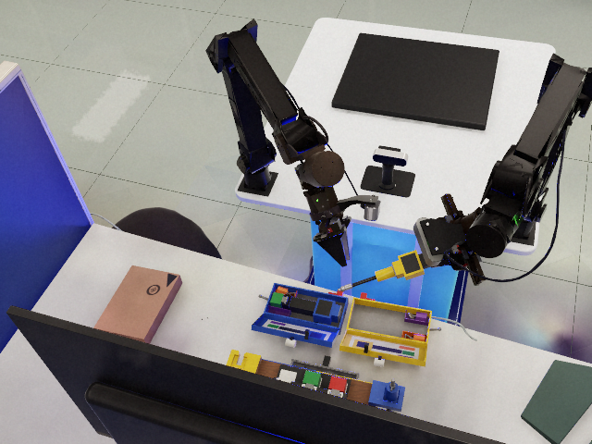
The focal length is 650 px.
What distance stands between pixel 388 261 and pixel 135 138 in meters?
1.475

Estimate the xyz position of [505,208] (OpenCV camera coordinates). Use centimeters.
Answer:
(32.5, -2.1, 100.5)

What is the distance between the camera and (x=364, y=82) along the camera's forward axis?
1.745 m

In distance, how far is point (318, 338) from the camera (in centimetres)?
123.4

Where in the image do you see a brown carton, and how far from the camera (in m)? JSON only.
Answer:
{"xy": [137, 321], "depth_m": 1.301}

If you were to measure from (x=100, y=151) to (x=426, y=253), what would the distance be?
2.035m

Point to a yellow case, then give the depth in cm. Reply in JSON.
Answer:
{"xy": [370, 318], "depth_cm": 130.5}

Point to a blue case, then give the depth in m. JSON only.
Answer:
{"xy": [307, 326], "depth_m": 1.284}

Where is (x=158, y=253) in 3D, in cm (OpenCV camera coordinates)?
(-30.7, 7.1, 144.8)

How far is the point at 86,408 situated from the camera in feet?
3.060

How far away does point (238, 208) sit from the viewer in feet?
8.254

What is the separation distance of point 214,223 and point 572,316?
1.303 metres

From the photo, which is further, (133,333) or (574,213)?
(574,213)

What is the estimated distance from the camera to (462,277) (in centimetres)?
206.4

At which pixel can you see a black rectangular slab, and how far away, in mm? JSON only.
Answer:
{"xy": [407, 92], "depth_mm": 1708}

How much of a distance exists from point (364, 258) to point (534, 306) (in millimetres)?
722

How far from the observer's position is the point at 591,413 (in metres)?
1.158

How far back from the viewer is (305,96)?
5.769ft

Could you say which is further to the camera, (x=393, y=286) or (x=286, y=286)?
(x=393, y=286)

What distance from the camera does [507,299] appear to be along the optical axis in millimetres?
2184

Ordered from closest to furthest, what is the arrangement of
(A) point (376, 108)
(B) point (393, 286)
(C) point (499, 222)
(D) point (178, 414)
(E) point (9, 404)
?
1. (D) point (178, 414)
2. (C) point (499, 222)
3. (E) point (9, 404)
4. (A) point (376, 108)
5. (B) point (393, 286)
